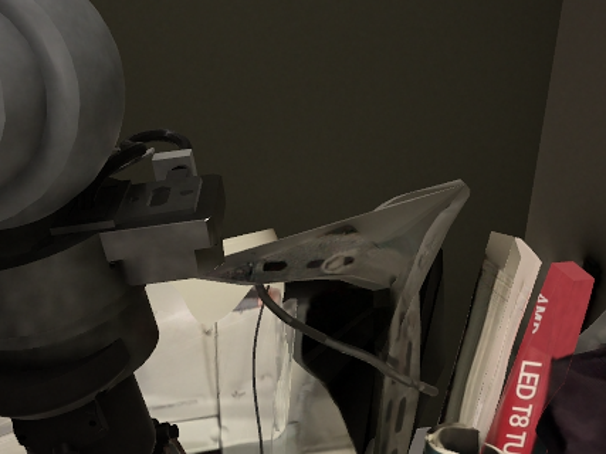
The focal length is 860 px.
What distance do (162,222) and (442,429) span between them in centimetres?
52.2

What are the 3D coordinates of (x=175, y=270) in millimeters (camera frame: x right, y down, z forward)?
(-44, 15, 301)

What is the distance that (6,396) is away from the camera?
303 millimetres

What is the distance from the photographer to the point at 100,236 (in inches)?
11.62

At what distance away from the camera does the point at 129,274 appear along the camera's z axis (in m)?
0.30

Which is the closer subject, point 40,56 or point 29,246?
point 40,56

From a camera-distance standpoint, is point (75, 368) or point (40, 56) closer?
point (40, 56)

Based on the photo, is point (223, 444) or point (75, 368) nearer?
point (75, 368)

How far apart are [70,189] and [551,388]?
0.59 metres

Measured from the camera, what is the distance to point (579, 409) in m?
0.76

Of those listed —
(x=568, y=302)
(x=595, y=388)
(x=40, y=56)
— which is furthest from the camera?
(x=595, y=388)

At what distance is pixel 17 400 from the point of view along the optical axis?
0.30 m

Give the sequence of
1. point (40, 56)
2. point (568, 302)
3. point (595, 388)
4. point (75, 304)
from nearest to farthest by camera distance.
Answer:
1. point (40, 56)
2. point (75, 304)
3. point (568, 302)
4. point (595, 388)

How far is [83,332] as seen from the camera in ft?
0.99

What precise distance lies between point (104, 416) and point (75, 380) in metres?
0.03

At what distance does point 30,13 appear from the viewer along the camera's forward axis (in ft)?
0.85

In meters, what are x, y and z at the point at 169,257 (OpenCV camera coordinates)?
(-0.046, 0.011, 0.299)

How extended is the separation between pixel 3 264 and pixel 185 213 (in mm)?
62

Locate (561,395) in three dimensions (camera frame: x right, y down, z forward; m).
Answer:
(0.232, 0.151, 0.773)

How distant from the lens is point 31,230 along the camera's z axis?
318 mm

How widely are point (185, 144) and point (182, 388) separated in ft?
1.42

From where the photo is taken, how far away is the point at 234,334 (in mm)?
787

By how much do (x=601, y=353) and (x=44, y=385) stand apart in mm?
645
